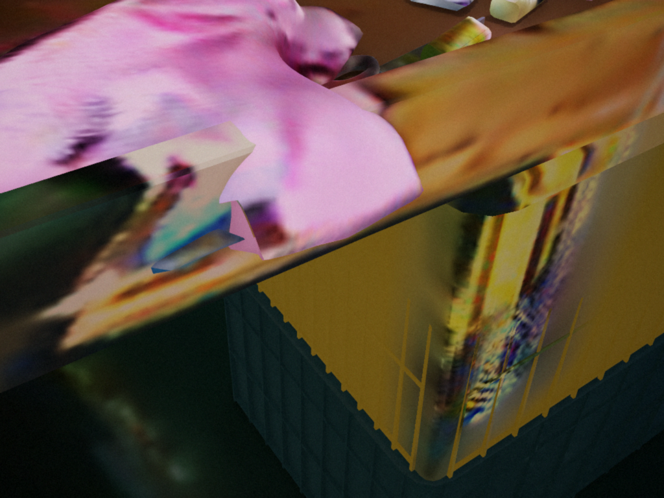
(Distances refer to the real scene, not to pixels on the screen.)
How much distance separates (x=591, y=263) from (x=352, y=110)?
32.4cm

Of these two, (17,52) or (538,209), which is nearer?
(17,52)

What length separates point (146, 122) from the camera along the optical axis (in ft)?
1.021

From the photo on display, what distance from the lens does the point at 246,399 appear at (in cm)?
105.4

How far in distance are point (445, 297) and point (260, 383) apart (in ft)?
1.676

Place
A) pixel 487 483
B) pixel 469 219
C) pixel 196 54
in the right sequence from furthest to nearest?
1. pixel 487 483
2. pixel 469 219
3. pixel 196 54

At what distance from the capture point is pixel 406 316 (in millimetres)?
552

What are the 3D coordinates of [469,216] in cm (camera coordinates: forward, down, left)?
(44.9, -1.9, -8.0)

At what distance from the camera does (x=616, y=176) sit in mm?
507

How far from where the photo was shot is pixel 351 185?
28.9 cm

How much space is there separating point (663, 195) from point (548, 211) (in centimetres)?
13.7

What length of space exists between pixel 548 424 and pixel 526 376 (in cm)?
18.0

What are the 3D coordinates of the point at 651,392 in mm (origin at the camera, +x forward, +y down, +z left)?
(928, 172, -383)

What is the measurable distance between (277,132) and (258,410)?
0.785 m

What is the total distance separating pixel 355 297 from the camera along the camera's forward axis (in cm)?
61.2

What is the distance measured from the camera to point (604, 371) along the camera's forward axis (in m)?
0.708

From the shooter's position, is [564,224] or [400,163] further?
[564,224]

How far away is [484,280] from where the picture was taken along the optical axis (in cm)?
48.6

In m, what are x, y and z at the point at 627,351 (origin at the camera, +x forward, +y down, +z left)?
(0.723, 0.095, -0.276)

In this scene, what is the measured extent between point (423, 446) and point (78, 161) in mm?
391

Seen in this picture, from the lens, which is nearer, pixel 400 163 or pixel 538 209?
pixel 400 163

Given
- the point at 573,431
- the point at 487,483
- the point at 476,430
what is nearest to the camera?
the point at 476,430

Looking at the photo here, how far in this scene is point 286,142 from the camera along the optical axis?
0.283 m
